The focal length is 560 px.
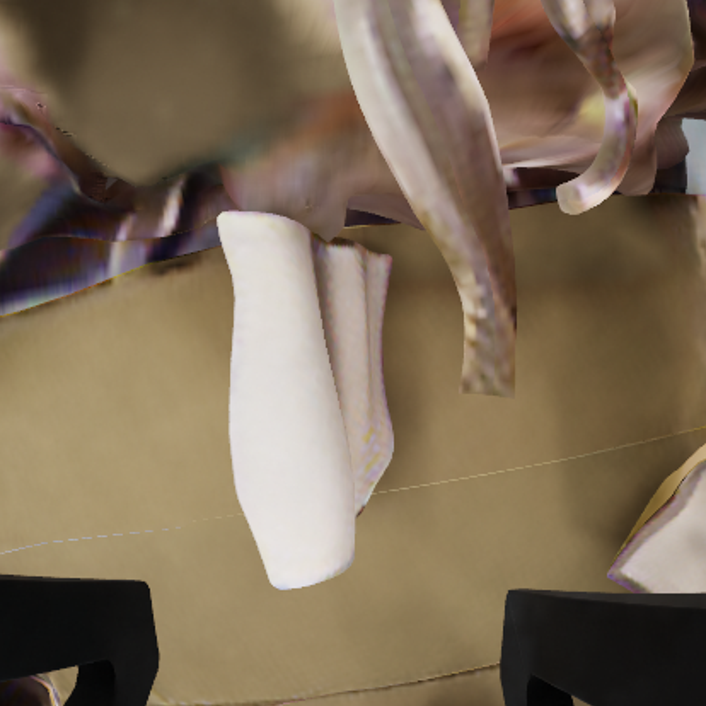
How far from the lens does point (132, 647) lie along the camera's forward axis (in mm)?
64

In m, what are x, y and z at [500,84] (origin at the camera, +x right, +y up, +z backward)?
(0.037, 0.069, -0.128)

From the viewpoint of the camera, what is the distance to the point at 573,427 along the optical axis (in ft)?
0.71

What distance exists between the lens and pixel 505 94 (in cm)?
12.7

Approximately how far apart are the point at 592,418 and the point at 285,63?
176 mm

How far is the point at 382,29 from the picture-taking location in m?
0.08

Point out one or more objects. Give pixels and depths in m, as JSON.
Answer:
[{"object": "folded off-white sheet", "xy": [319, 459], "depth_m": 0.135}]

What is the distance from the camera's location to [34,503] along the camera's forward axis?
0.22m

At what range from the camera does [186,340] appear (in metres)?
0.21

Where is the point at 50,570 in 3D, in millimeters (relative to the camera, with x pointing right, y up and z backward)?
(-144, -99, -224)

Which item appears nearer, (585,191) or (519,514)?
(585,191)

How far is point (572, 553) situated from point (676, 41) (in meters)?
0.20

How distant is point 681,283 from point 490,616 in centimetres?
16.9

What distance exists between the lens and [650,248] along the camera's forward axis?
21.0 centimetres

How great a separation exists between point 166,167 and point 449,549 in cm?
18.0

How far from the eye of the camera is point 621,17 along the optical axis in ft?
0.30

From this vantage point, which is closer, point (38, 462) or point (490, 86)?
point (490, 86)

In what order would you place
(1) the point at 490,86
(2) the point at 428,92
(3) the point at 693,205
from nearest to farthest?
(2) the point at 428,92 < (1) the point at 490,86 < (3) the point at 693,205
